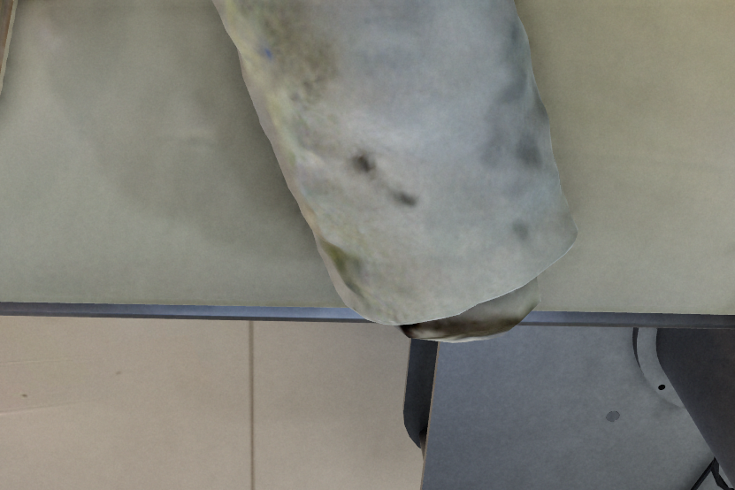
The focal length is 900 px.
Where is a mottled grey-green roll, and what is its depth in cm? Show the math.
Pixel: (381, 89)
Edges: (291, 193), (540, 97)
Apparent span = sqrt((540 - 291)**2 + (193 - 97)**2) = 267 px
Physical span ~ 3.9 cm
Distance from the camera = focal length * physical span / apparent span = 900 * 3.9 / 267 = 13.1 cm
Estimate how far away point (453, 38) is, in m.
0.12
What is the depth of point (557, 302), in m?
0.19
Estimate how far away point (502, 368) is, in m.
0.84
